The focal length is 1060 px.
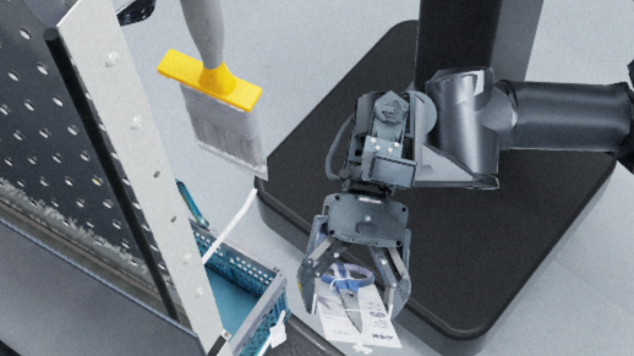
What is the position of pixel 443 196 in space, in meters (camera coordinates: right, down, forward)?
(0.255, 0.037, 2.125)

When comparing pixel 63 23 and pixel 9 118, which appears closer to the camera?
pixel 63 23

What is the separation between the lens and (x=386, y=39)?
2.313 meters

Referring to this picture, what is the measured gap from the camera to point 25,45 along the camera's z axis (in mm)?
497

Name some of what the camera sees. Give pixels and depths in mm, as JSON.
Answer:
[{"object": "pegboard display", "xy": [64, 330], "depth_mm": 419}]

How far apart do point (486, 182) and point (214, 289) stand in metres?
0.508

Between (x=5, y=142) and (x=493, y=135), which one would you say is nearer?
(x=5, y=142)

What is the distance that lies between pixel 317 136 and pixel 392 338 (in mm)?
1216

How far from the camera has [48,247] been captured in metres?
0.297

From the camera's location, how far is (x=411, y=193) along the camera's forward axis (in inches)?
83.89

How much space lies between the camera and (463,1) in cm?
167.1

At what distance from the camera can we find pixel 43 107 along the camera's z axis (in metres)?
0.557

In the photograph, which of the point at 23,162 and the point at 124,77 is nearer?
the point at 124,77

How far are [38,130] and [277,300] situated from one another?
29.75 inches

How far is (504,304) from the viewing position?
2016 millimetres

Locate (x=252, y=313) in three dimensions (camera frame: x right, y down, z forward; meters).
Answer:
(-0.078, 0.164, 1.284)

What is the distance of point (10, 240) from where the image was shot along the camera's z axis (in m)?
0.315
